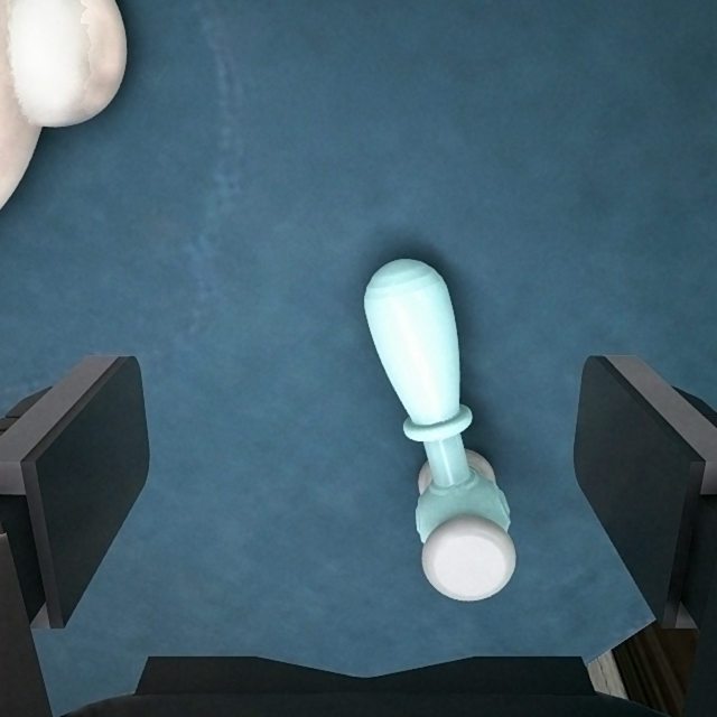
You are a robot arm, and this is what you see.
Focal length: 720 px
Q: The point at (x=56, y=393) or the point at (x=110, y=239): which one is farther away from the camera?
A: The point at (x=110, y=239) is the more distant one.
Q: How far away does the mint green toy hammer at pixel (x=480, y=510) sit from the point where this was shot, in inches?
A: I'd estimate 10.8 inches.
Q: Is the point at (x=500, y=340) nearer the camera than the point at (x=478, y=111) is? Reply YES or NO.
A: NO
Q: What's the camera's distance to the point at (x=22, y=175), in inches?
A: I'd estimate 10.1 inches.
